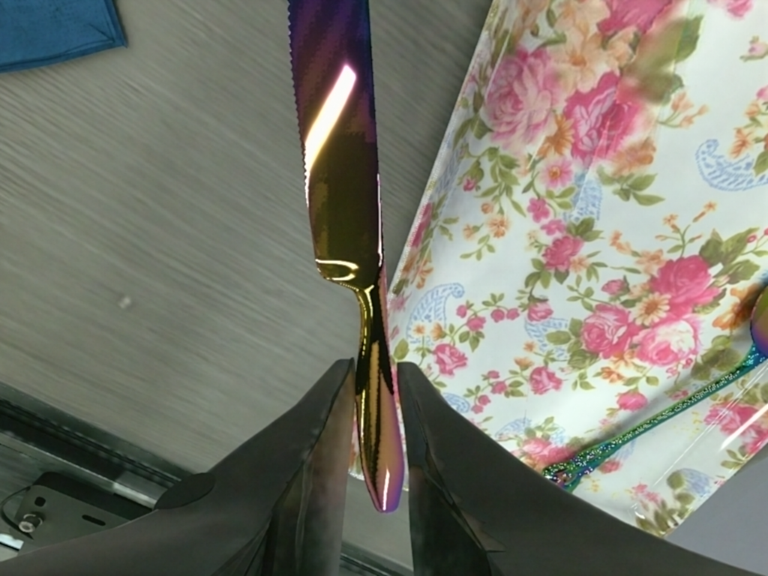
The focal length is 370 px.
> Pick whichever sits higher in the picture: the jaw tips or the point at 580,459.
the jaw tips
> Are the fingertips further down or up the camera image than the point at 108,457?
up
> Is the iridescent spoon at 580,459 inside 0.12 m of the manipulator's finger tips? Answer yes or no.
no
